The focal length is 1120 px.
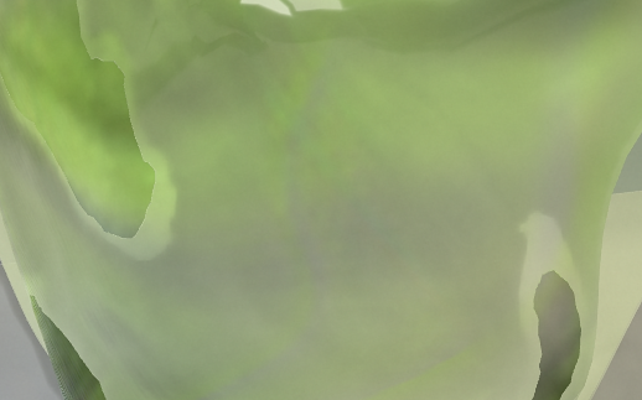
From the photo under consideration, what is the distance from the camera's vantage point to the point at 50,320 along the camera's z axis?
0.131 metres

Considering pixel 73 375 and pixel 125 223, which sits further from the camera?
pixel 73 375

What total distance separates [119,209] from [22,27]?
1.9 cm

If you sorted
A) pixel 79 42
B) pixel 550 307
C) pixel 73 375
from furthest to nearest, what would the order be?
pixel 73 375 > pixel 550 307 > pixel 79 42

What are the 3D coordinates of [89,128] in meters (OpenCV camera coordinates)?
(-0.019, -0.006, 0.090)

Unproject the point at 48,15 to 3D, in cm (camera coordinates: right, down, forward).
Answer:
(-2.0, -1.4, 8.3)

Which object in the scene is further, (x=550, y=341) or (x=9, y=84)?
(x=550, y=341)

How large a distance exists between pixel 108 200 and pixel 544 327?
48mm

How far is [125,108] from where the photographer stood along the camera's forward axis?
86 mm

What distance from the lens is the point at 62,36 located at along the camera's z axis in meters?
0.084

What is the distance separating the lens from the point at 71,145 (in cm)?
9.5

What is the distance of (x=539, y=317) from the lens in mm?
114

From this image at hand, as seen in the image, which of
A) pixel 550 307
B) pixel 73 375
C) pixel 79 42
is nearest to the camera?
pixel 79 42

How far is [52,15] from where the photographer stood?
0.270 ft

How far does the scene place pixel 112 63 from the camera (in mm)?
83

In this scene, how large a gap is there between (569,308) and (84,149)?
0.177 feet

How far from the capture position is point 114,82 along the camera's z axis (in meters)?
0.084

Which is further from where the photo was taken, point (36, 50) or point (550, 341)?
point (550, 341)

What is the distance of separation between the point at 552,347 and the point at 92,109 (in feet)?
0.194

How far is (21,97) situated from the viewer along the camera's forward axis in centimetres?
9.7

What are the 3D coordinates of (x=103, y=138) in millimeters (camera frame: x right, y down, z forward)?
(-17, -5, 90)
